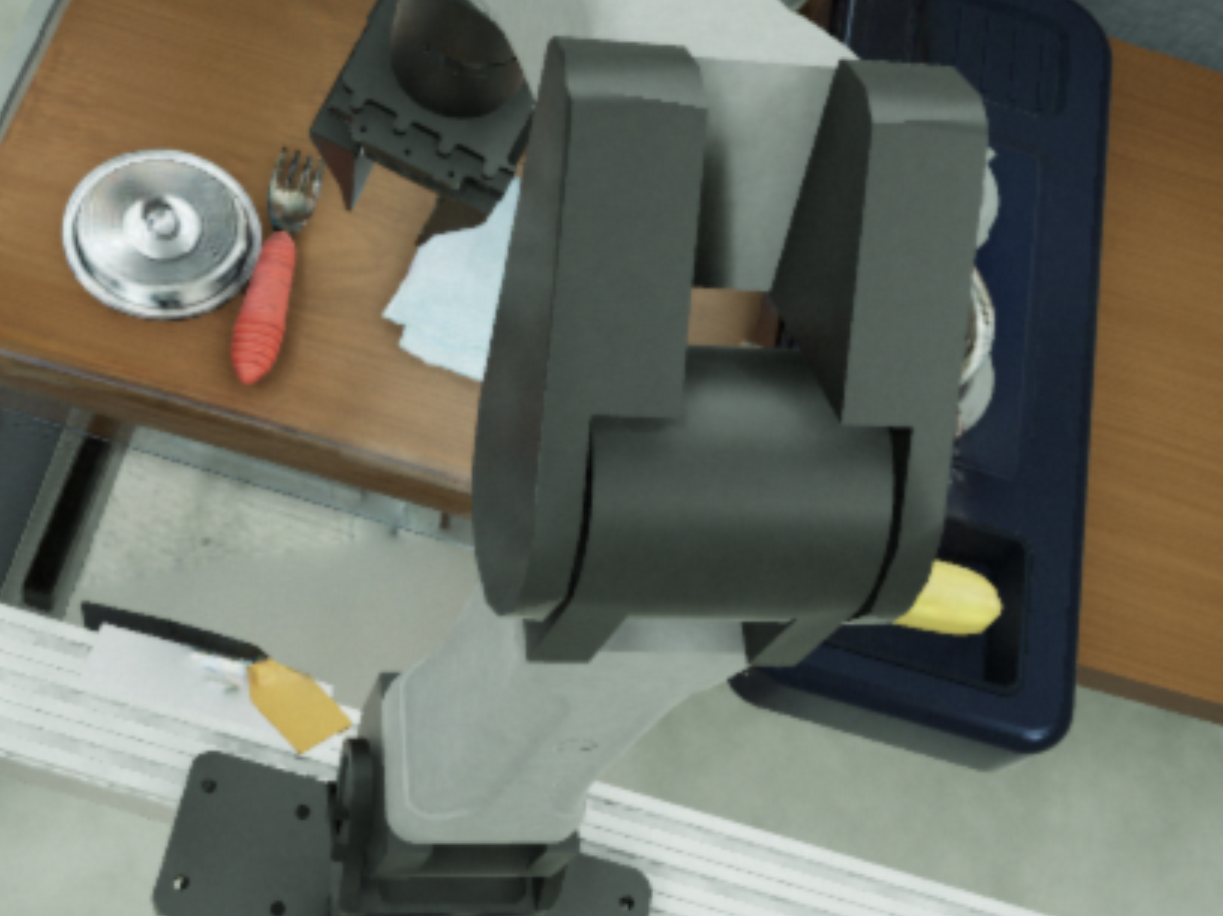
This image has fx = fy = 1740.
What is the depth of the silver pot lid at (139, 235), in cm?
84.4
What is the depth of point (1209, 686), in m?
0.85
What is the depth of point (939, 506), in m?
0.37
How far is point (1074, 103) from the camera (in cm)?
92.6
